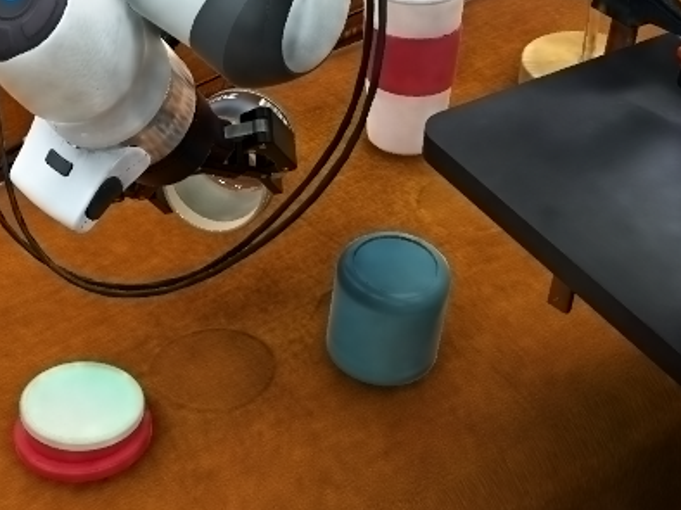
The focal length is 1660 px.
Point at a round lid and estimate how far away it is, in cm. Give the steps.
Pixel: (64, 410)
Edges: (19, 406), (144, 406)
Size in the image = 144 - 19 = 125 px
Real size ≈ 8.5 cm
Distance = focal length * real size / size in the image = 1660 * 8.5 / 125 = 112.9 cm
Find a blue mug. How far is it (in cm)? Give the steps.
Pixel: (403, 317)
Edges: (371, 383), (401, 233)
Size in the image = sqrt((401 - 371)^2 + (383 - 233)^2) = 153 px
Real size ≈ 11.1 cm
Distance = focal length * real size / size in the image = 1660 * 11.1 / 153 = 120.4 cm
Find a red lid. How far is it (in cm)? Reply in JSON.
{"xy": [82, 462], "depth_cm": 112.1}
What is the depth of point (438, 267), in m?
1.183
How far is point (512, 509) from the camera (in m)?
1.178
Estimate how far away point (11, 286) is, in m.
1.312
